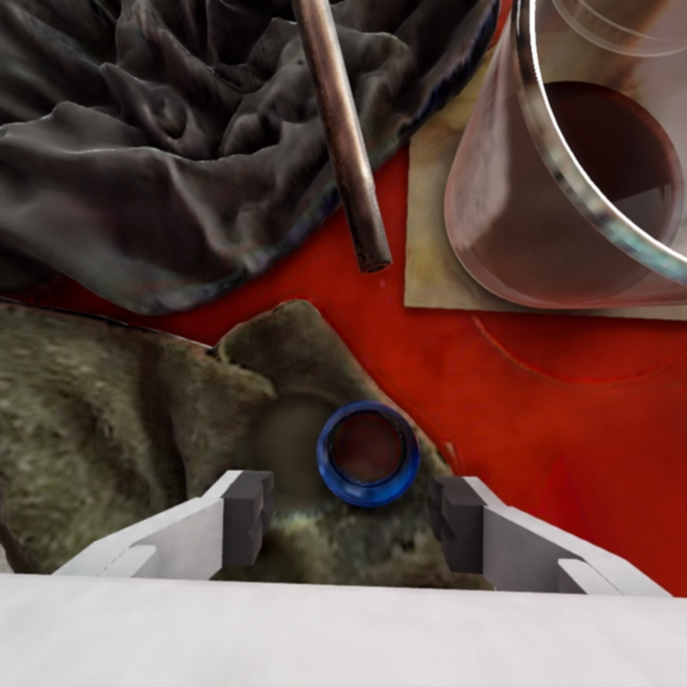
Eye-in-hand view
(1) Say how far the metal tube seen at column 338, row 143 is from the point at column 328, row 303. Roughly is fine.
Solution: Just about 6 centimetres.
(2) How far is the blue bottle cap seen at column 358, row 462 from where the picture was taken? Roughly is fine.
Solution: 10 centimetres.
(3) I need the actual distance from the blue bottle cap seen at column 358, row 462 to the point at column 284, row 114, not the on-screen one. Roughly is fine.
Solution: Somewhere around 15 centimetres.
